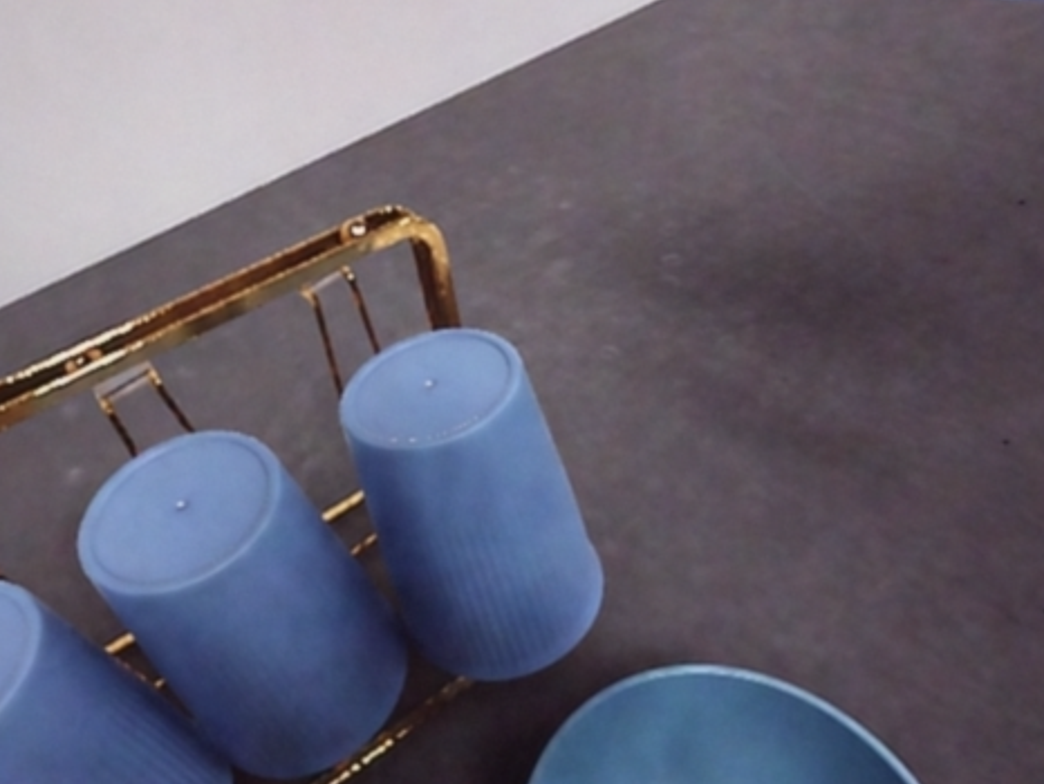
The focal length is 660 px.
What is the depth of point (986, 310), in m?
0.387
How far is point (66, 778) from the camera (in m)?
0.166
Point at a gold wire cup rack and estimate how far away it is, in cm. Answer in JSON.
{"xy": [310, 269], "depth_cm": 20.0}
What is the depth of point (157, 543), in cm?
17.3
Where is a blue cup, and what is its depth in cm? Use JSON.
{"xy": [220, 554], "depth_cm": 16.8}
